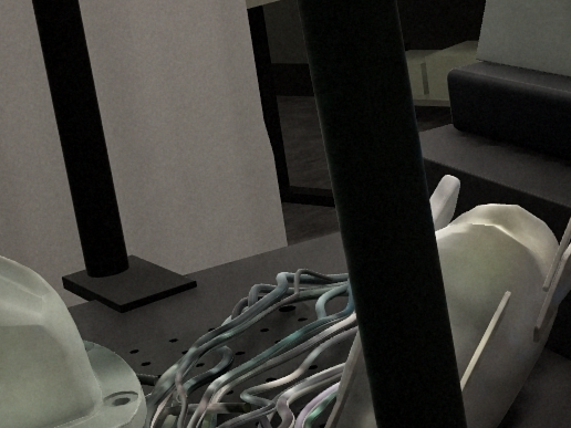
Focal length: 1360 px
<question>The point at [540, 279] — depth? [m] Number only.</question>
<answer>0.654</answer>
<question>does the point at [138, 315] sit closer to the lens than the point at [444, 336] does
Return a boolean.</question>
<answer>False</answer>
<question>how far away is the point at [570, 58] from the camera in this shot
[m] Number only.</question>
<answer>0.792</answer>
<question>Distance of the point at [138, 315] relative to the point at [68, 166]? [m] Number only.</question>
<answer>0.134</answer>
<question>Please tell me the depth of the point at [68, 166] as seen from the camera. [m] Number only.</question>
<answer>0.987</answer>
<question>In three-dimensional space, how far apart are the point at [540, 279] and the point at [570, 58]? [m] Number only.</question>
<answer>0.189</answer>
